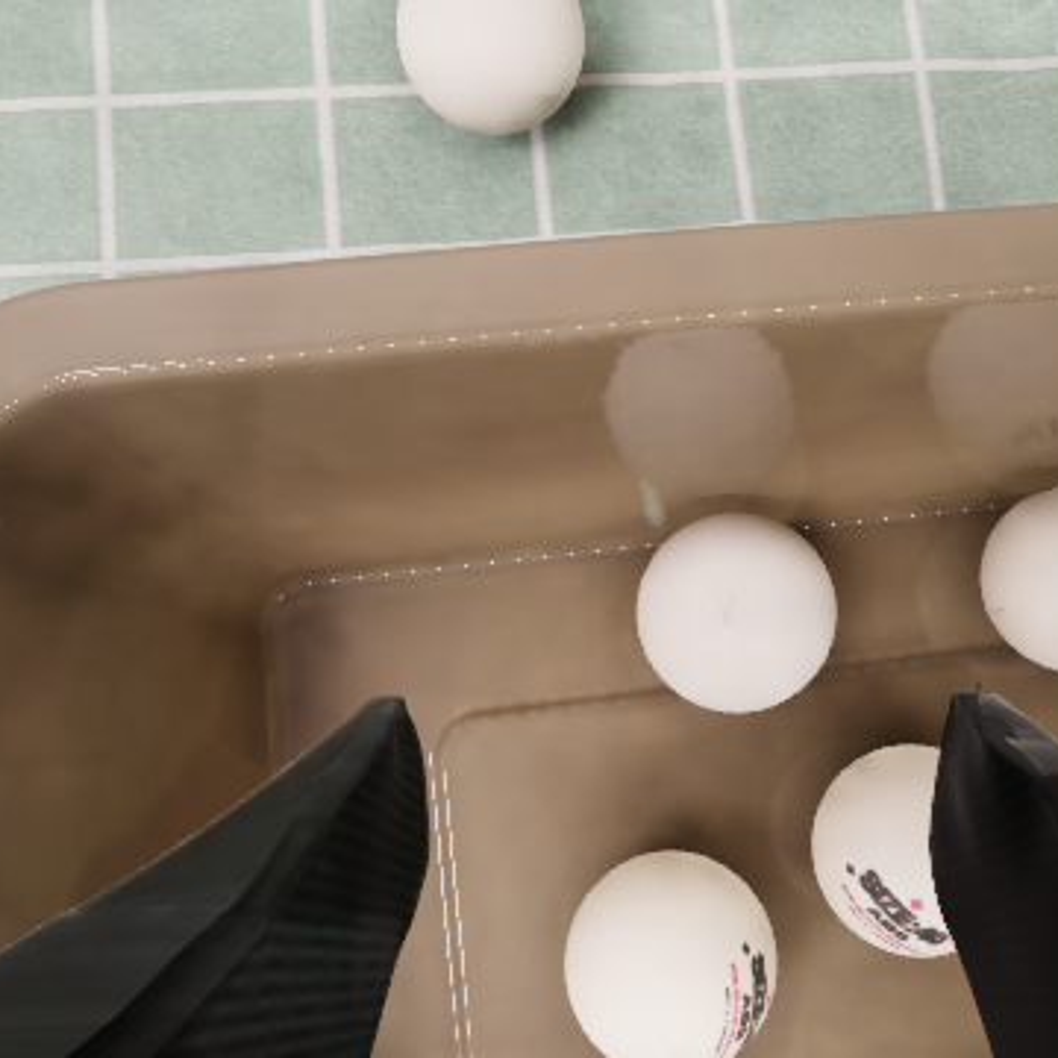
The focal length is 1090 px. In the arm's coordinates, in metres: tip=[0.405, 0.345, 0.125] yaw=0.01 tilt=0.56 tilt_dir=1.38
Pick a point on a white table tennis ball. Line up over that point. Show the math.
White table tennis ball: at (747, 639)
Going straight down, the gripper lands at: (621, 728)
Gap right in the image ≈ 0.020 m
Gap up in the image ≈ 0.017 m
Image right, in the arm's axes = (cos(yaw), sin(yaw)) = (cos(0.01), sin(0.01)) = (1.000, 0.010)
Image up, in the arm's axes = (-sin(yaw), cos(yaw)) = (-0.010, 1.000)
Move = gap right * image right + gap up * image up = 0.020 * (1.000, 0.010) + 0.017 * (-0.010, 1.000) = (0.020, 0.017) m
Target = tip + move = (0.405, 0.345) + (0.020, 0.017) = (0.425, 0.362) m
Distance to move = sqrt(0.020^2 + 0.017^2) = 0.026 m
Lined up before the move (within 0.02 m)? 0.026 >= 0.02, so no
